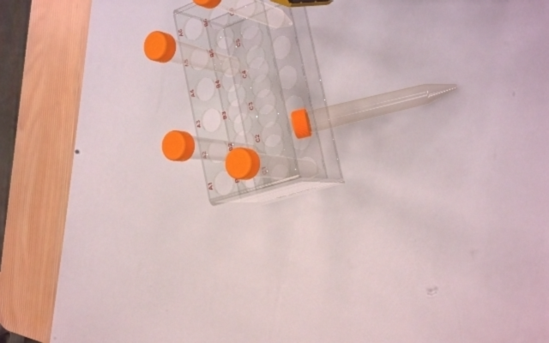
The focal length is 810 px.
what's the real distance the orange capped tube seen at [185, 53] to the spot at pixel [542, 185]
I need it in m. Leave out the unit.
0.263

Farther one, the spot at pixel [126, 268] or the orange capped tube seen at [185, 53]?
spot at pixel [126, 268]

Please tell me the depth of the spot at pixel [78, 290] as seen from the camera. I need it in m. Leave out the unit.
0.753

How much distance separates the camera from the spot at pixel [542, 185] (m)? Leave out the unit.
0.543

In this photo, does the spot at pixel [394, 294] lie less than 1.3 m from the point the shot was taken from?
Yes.

